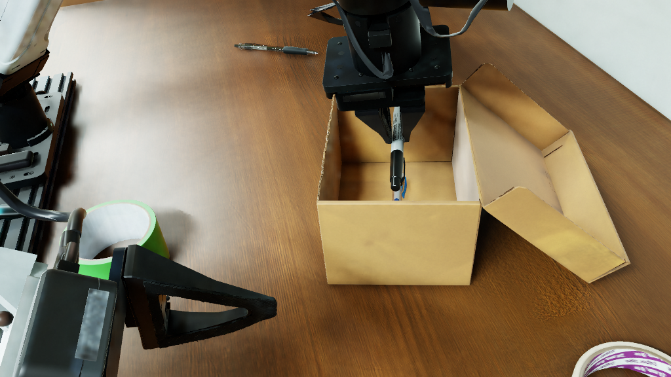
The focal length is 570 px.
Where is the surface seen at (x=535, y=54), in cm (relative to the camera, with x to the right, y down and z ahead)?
(29.7, -19.9, 84.9)

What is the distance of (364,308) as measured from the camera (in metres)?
0.51

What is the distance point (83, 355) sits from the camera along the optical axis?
0.581ft

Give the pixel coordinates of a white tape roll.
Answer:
(641, 362)

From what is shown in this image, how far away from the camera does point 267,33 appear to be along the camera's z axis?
978 millimetres

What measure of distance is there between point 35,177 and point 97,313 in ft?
1.72

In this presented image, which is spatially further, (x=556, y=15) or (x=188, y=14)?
(x=188, y=14)

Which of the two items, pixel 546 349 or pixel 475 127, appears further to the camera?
pixel 475 127

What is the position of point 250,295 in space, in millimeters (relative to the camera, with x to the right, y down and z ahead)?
(-43, 55, 291)

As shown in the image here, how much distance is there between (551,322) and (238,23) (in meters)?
0.76

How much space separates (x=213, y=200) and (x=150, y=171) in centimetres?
10.8

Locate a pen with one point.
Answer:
(274, 50)

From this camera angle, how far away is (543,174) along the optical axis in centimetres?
60.4

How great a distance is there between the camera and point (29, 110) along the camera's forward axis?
674 millimetres

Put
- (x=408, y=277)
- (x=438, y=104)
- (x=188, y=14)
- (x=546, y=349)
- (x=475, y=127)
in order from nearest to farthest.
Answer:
(x=546, y=349)
(x=408, y=277)
(x=475, y=127)
(x=438, y=104)
(x=188, y=14)

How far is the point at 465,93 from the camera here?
23.59 inches

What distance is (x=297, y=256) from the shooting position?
566mm

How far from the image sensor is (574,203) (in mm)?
565

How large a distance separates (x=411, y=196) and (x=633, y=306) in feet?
0.78
